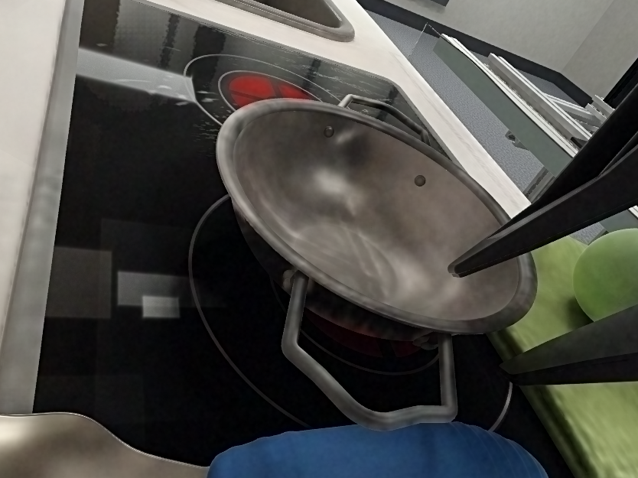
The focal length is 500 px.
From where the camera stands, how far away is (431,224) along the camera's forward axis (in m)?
0.176

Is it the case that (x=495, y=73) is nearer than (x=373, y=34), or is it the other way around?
(x=373, y=34)

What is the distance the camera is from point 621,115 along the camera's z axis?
122 millimetres

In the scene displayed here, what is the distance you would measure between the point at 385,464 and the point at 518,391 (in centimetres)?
7.5

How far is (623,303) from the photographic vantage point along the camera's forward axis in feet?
0.522

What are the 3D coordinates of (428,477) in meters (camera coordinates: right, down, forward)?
(0.021, 0.045, 0.093)

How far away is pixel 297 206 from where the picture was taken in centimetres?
16.7

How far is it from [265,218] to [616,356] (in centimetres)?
9.8

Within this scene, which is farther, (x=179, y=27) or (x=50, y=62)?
(x=179, y=27)

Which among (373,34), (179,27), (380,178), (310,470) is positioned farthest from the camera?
(373,34)

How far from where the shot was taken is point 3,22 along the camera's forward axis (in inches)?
7.68

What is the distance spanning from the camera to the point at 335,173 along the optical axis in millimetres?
179

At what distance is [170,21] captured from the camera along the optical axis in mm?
252

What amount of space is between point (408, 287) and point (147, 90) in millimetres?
124

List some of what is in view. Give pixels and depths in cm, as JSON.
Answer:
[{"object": "silver metal pan", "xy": [356, 174], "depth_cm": 18.1}]

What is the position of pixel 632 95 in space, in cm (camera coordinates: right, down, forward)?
(7.8, -3.5, 12.2)

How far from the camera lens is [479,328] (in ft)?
0.362

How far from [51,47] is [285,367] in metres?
0.161
